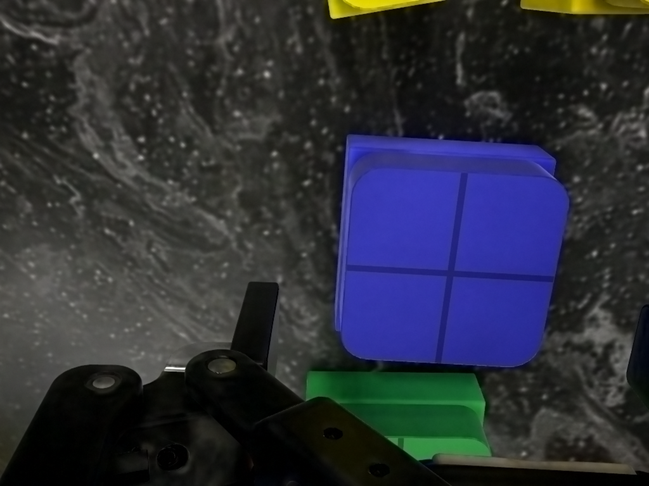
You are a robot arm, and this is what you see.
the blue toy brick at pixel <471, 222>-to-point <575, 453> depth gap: 7.3 cm.
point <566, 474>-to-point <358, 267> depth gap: 9.5 cm.
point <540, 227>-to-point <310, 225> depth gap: 3.9 cm.
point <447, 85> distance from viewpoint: 20.7 cm.
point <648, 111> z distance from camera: 20.9 cm.
